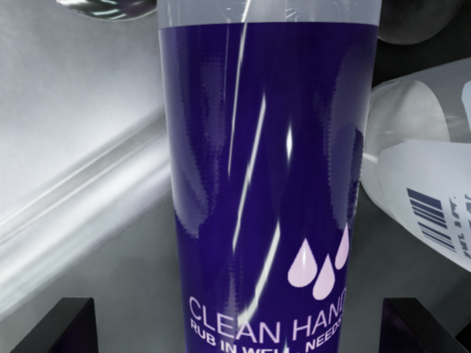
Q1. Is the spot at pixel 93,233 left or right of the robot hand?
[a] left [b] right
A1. a

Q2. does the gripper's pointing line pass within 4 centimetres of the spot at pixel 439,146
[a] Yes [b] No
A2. b

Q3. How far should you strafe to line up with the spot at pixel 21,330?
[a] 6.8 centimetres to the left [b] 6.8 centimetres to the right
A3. a

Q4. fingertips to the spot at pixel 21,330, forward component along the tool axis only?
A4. 1.3 centimetres.

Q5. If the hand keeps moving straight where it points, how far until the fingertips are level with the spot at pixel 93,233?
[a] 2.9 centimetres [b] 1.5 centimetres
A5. b

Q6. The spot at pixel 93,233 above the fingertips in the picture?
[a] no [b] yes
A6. b

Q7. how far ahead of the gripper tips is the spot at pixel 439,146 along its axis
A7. 0.8 centimetres.

